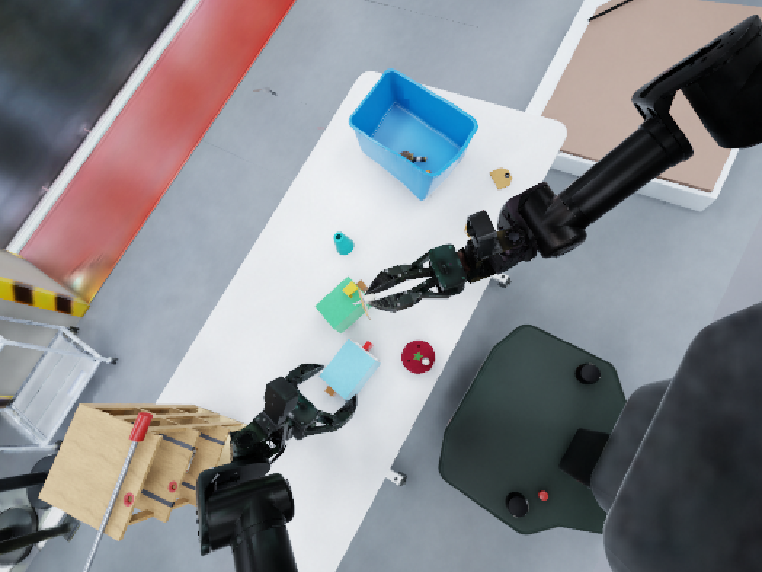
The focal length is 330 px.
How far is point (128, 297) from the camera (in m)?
1.965
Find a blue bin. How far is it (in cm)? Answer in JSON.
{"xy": [425, 112], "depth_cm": 84.2}
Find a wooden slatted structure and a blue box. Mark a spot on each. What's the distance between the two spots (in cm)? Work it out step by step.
Wooden slatted structure: pixel (146, 488), depth ~ 60.7 cm
Blue box: pixel (357, 373), depth ~ 70.2 cm
Difference across the image ~ 42.7 cm
Depth difference = 70.2 - 60.7 = 9.5 cm
Total distance = sqrt(difference across the image**2 + depth difference**2) = sqrt(42.7**2 + 9.5**2) = 43.7 cm
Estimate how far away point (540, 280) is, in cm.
149.3
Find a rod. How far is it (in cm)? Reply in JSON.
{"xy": [137, 434], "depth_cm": 51.9}
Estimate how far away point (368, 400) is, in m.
0.739
